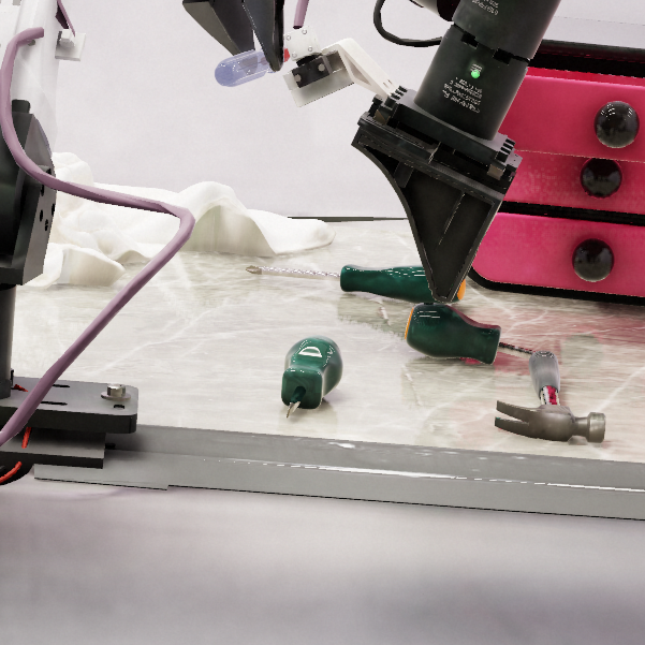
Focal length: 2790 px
How far would I have to move to get from the hammer at pixel (544,381) to the blue screwdriver at pixel (247,63) in a straight line? Roughly 0.38 m in a straight line.
How far would I have to move to get from the short green screwdriver at pixel (319,374) to the point at (102,528) in a straight line? Roughly 0.30 m in a straight line.
How far would I have to move to get from the point at (548,233) to the point at (621,429) in a straight line? Roughly 0.39 m in a straight line.
How far would I have to move to get from the point at (94,385) to the point at (627,340) in a straight line? Roughly 0.51 m in a straight line.
How far would I have to move to get from the point at (641,234) to the point at (599,632) in a straight line? Roughly 0.79 m in a straight line.
I want to know how far the hammer at pixel (544,381) is from the camera. 1.69 m or so.
